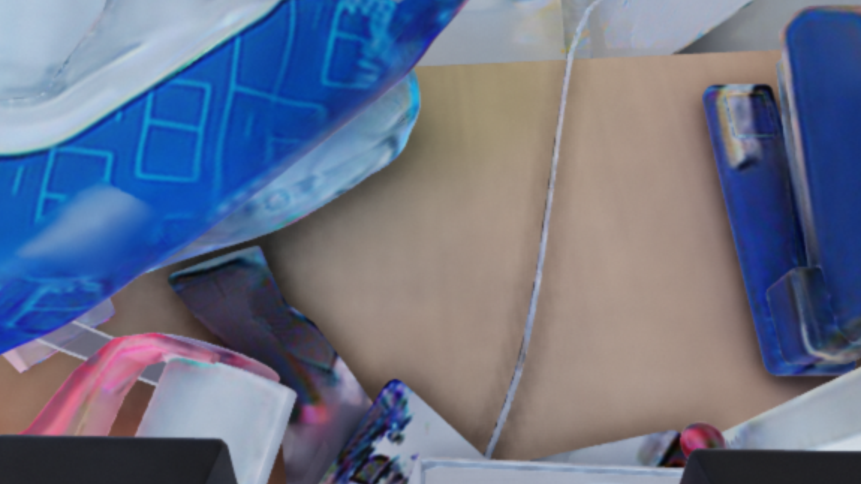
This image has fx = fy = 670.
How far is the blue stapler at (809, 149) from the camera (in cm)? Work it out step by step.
Actual span ~ 12.5 cm
Edges: (783, 24), (856, 365)
Span in the image = sqrt((856 - 783)**2 + (365 - 24)**2) = 349 px
Depth = focal length * actual span / span in the image = 670 * 12.5 / 349 = 24.0 cm
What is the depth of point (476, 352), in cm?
23.7
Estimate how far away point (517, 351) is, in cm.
23.7
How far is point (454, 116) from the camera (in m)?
0.291
